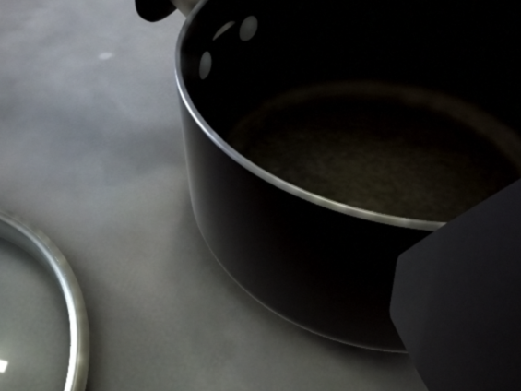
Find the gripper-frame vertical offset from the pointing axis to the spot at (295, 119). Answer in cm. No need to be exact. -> For the arm to point straight at the spot at (295, 119), its up/down shift in gripper coordinates is 3 cm down.
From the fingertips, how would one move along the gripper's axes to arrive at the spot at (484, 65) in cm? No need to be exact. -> Approximately 14 cm to the right, 0 cm up and 19 cm forward.
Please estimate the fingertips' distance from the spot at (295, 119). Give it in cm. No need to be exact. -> The gap is 20 cm.
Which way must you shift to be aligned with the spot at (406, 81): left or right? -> Looks like right.
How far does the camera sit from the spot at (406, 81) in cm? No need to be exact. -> It's 29 cm away.
